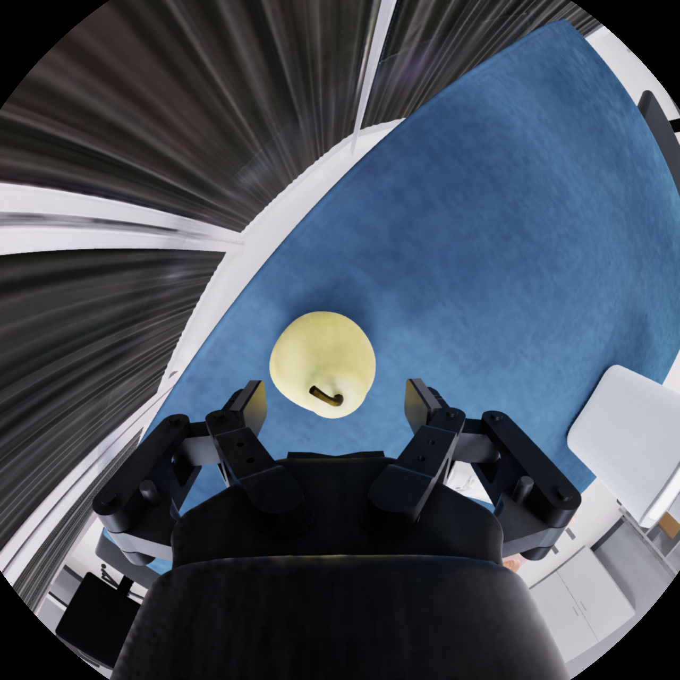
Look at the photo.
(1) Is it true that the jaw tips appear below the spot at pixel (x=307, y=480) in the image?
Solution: No
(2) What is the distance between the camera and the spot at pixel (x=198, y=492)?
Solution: 27.0cm
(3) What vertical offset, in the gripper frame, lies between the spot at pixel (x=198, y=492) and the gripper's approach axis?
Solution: Down: 17.4cm
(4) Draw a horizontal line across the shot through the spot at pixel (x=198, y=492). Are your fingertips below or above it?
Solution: Above
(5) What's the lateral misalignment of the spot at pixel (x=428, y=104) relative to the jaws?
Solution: Right: 8.0cm
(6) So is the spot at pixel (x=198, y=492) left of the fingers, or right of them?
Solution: Left
